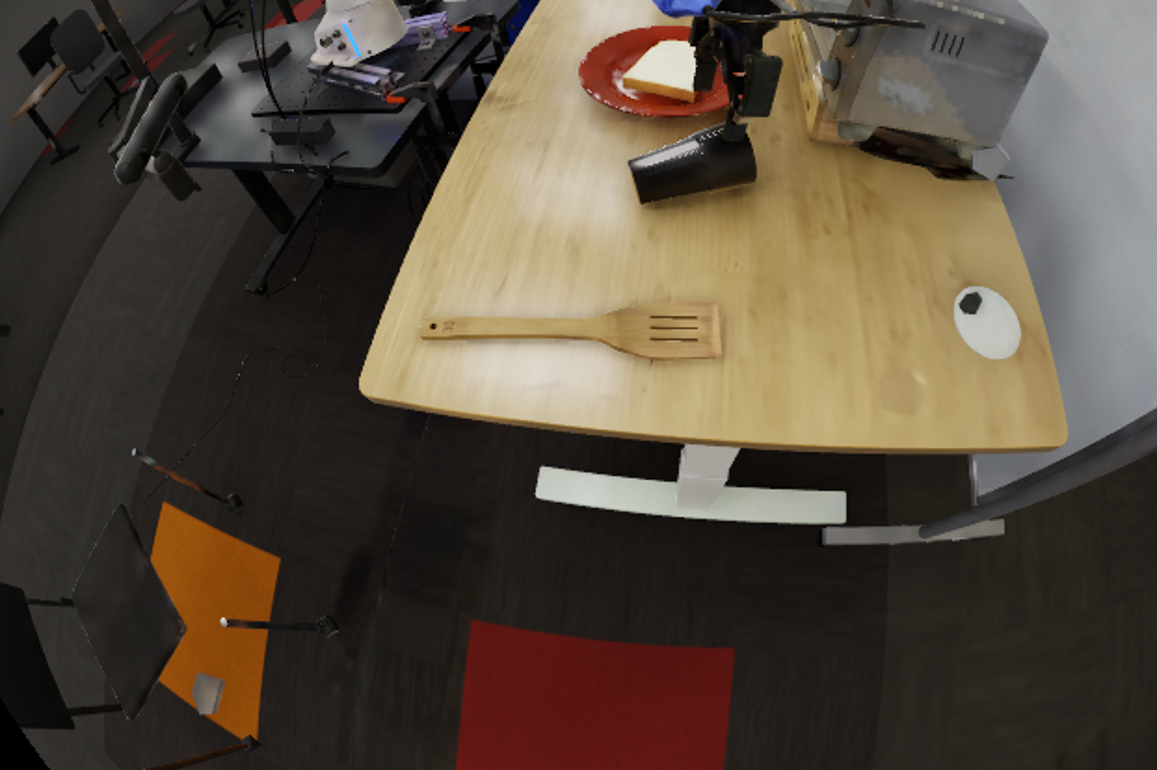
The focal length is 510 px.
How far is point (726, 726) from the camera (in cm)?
86.8
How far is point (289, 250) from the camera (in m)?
1.608
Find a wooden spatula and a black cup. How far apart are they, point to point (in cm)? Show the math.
Wooden spatula: pixel (637, 326), depth ≈ 47.5 cm
Black cup: pixel (655, 179), depth ≈ 52.1 cm
Offset in the image plane ≈ 15.4 cm
Depth offset = 52.1 - 47.5 = 4.6 cm
Distance = √(offset in the image plane² + depth offset²) = √(15.4² + 4.6²) = 16.1 cm
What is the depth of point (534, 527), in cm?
112.7
